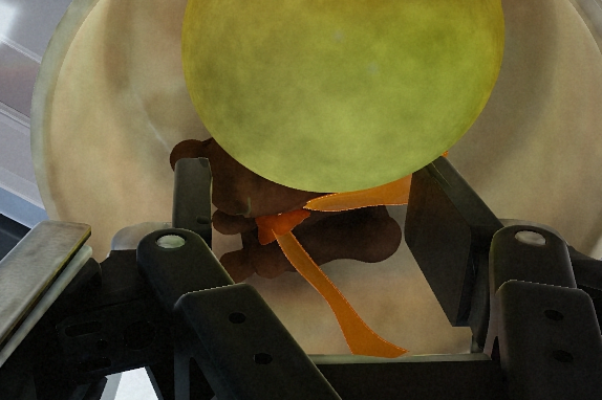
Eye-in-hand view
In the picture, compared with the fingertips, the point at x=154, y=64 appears higher.
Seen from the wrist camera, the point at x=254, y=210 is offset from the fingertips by 1 cm to the left.
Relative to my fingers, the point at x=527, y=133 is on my right.
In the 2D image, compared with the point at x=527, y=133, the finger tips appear lower.
